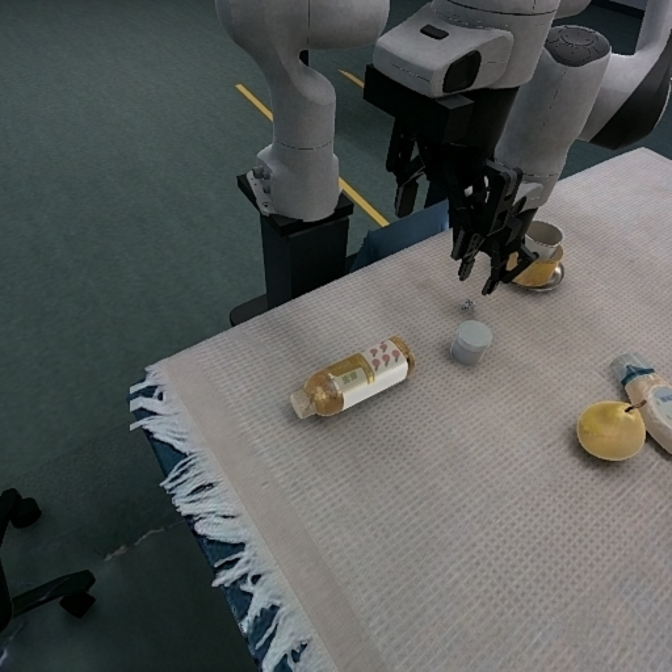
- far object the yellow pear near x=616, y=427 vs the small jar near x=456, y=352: the small jar
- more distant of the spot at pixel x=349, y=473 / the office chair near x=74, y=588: the office chair near x=74, y=588
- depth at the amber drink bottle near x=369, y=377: 592 millimeters
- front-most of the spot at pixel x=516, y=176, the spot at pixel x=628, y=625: the spot at pixel x=516, y=176
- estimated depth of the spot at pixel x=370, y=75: 344 millimeters
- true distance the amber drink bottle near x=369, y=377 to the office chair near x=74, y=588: 983 millimeters
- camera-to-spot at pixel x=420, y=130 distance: 328 millimeters
